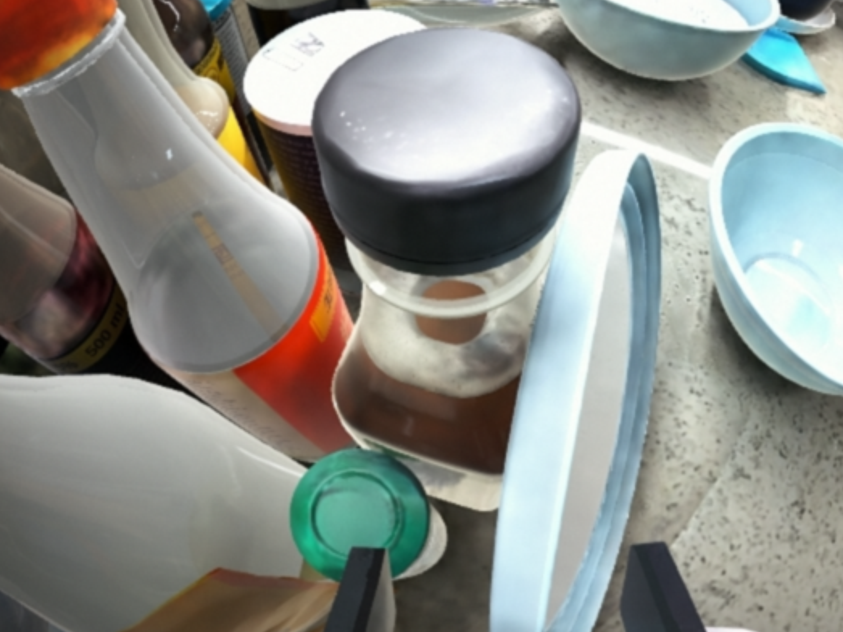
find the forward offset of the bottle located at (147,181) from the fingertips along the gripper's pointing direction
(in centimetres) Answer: 0.8 centimeters
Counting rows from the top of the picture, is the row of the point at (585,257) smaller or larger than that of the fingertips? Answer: Smaller
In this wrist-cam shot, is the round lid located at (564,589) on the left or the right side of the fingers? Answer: Right
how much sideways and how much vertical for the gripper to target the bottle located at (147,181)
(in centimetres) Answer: Left: 7.7 centimeters and up: 8.4 centimeters
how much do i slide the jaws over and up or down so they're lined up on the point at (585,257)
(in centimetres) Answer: Right: 1.4 centimeters and up: 6.7 centimeters
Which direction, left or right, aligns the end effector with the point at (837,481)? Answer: Right
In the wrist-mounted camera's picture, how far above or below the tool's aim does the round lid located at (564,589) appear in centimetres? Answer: Down: 6.8 centimeters
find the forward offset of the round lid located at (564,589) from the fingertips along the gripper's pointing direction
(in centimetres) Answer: 6.1 centimeters
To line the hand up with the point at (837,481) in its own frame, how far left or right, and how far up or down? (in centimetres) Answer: Right: 20.7 centimeters and down: 8.5 centimeters
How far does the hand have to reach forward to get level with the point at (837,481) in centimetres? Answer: 12.7 centimeters
